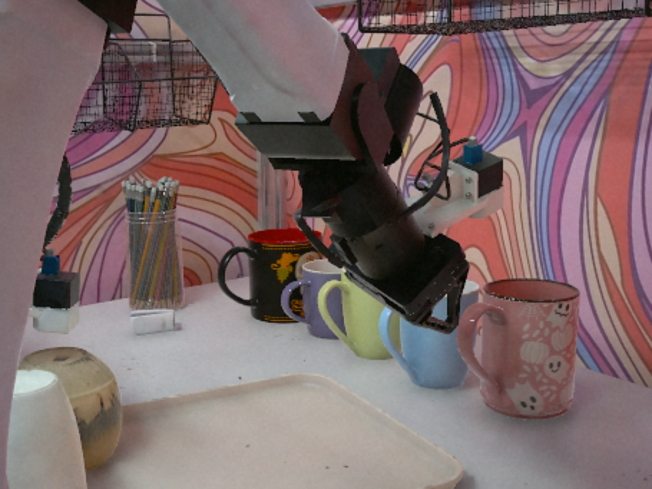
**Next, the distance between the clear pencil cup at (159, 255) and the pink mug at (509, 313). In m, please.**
0.551 m

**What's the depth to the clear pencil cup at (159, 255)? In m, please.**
1.114 m

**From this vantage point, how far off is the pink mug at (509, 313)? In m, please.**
0.738 m

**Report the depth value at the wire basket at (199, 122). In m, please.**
1.183 m

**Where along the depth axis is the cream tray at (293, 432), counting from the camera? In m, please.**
0.723 m

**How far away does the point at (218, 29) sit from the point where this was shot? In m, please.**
0.402 m

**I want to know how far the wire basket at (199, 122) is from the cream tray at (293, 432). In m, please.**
0.599 m

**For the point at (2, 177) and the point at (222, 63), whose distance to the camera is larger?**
The point at (222, 63)

